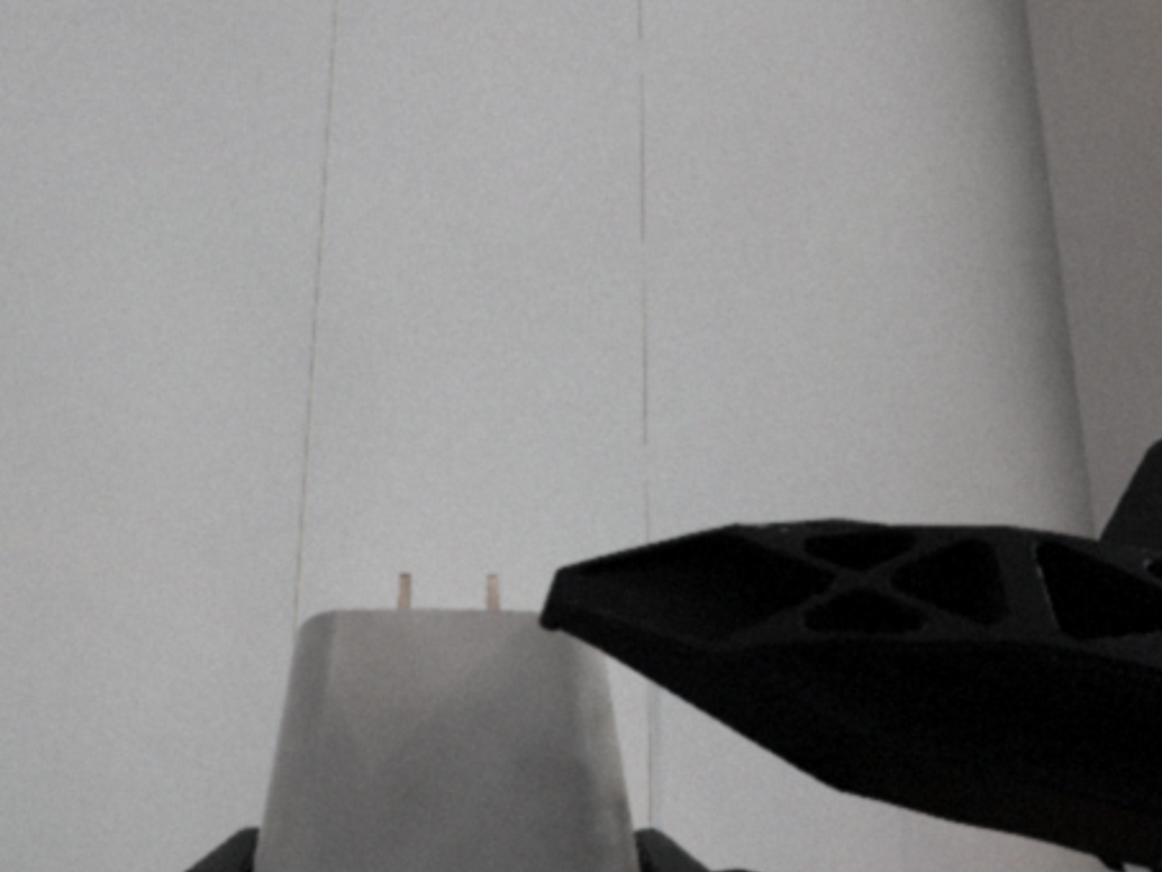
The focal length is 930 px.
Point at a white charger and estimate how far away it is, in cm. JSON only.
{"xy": [442, 763], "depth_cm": 9.9}
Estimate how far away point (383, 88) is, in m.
0.971
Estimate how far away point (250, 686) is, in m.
0.786
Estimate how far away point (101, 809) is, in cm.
70.9
